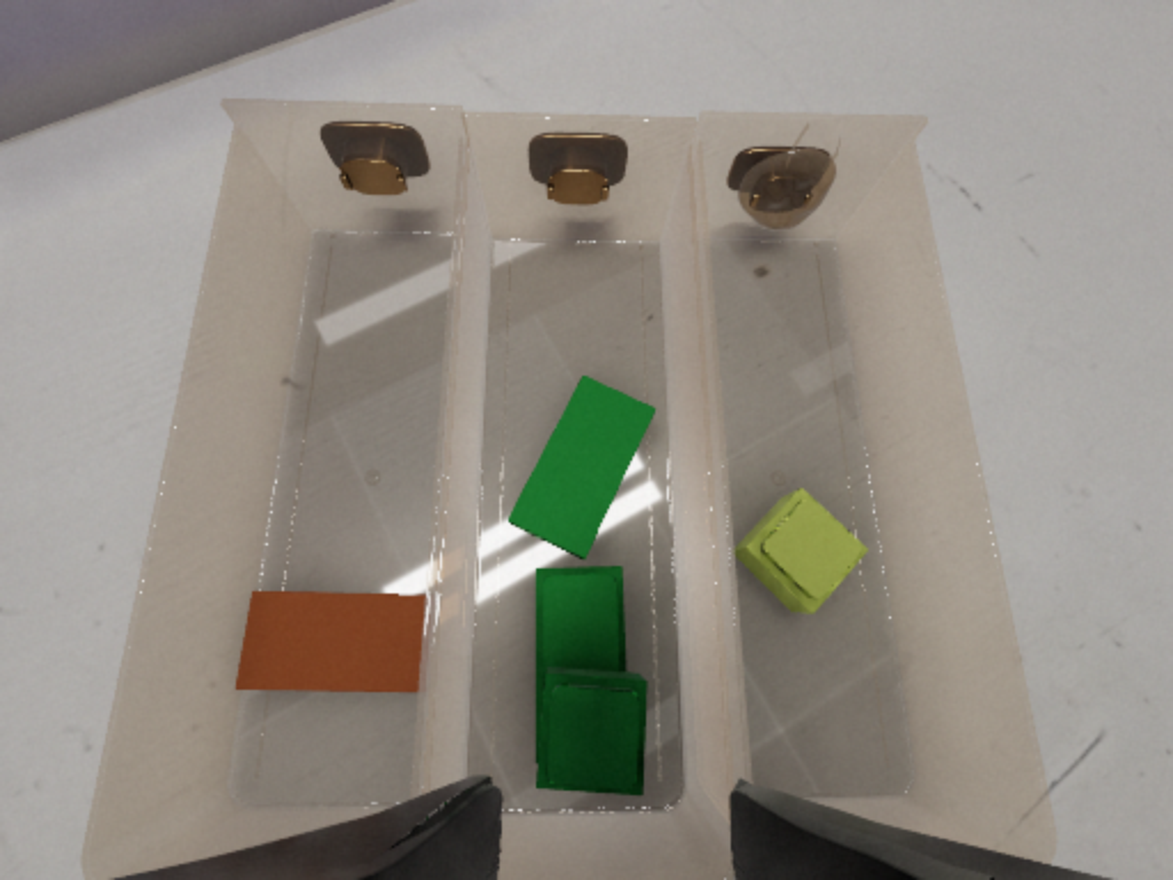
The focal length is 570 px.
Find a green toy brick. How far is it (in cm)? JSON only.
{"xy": [605, 441], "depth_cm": 21.7}
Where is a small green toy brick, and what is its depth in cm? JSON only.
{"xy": [612, 725], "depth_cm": 16.9}
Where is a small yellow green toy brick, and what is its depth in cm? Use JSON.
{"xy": [812, 555], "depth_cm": 19.9}
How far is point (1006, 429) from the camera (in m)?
0.243
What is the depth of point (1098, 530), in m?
0.232
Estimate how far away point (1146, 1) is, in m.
0.316
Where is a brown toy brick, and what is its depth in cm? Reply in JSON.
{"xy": [298, 656], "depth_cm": 19.3}
